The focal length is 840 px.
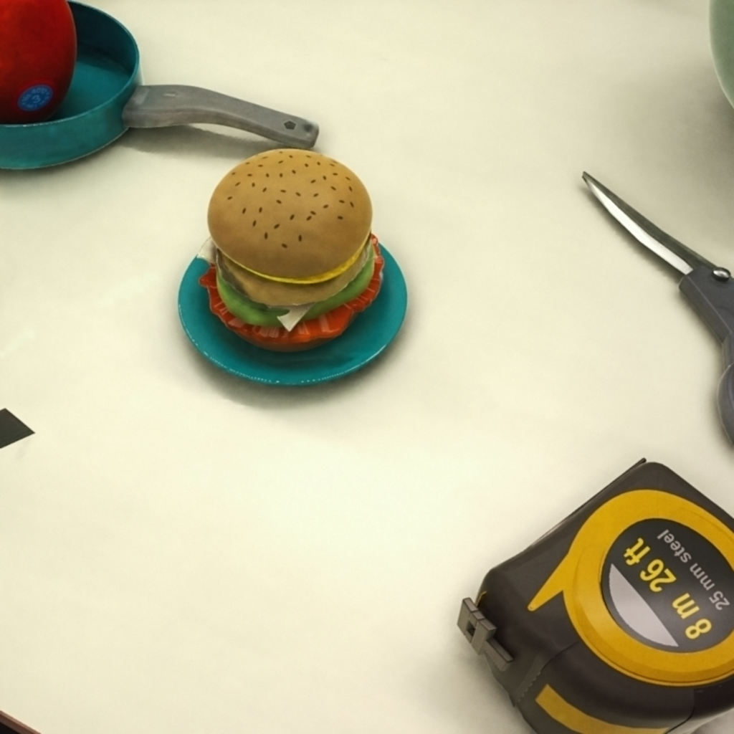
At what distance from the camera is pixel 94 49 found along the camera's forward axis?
48.7 cm

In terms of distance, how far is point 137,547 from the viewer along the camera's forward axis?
30.2 cm

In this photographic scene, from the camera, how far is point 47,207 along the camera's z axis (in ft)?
1.347

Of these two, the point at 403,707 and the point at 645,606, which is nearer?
the point at 645,606

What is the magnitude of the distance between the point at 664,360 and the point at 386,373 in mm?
121

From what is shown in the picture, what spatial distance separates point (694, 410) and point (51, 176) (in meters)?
0.325

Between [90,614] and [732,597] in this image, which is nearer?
[732,597]

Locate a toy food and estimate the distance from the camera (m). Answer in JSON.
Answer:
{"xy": [322, 324], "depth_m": 0.342}

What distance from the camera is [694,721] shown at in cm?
23.8

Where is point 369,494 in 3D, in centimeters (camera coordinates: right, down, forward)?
(0.1, 4.8, 31.9)

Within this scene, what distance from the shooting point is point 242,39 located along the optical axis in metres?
0.507

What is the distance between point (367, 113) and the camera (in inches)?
18.32

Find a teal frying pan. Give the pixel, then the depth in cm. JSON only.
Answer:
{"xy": [102, 69], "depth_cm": 48.0}

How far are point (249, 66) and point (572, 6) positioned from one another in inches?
8.47

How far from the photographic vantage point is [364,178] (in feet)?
1.416

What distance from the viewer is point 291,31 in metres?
0.514

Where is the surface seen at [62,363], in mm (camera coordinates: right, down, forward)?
(-128, -2, 352)

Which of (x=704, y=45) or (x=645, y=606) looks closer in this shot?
(x=645, y=606)

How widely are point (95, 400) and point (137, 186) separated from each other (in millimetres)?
132

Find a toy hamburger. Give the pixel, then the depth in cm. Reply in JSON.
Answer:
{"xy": [297, 213], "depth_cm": 31.2}
